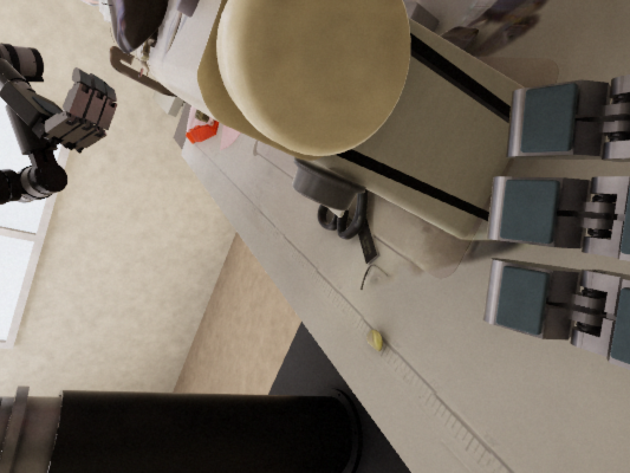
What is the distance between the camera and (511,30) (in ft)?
1.037

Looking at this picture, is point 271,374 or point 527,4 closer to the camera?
point 527,4

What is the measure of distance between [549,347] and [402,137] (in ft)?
0.499

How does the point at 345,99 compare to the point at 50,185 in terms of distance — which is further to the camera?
the point at 50,185

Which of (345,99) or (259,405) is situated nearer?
(345,99)

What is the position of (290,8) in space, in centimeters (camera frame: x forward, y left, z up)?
(14.1, 0.9, 7.9)

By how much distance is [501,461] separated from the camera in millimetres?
246

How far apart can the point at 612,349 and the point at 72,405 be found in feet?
2.223

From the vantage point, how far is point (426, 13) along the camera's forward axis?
0.376 meters

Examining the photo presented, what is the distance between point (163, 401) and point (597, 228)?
691 mm

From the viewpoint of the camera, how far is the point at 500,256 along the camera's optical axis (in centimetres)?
27.9

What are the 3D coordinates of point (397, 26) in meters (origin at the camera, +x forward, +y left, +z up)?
(0.160, -0.033, 0.083)

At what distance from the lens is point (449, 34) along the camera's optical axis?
0.347 metres

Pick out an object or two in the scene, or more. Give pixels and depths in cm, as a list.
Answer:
- black handled scissors (362,215): 40.1 cm

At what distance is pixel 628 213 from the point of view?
0.122 metres

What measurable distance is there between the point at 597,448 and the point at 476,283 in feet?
0.377

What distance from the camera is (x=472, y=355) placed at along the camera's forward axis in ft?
0.915

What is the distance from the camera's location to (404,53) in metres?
0.166
